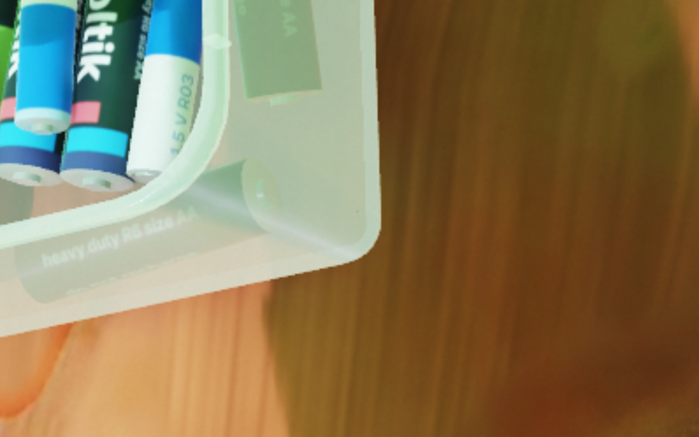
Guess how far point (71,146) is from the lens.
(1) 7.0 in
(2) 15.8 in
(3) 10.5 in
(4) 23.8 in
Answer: (4)
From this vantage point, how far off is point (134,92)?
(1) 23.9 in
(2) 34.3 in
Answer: (1)
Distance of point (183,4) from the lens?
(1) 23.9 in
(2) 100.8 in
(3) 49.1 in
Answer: (1)
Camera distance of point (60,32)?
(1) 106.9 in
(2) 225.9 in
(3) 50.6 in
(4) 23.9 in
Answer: (4)
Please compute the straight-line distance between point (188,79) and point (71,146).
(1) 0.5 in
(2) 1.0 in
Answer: (2)
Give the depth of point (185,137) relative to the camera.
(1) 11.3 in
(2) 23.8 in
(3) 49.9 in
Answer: (2)
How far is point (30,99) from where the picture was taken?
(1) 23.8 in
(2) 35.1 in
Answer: (1)
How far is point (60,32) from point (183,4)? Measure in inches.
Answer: 0.9 in
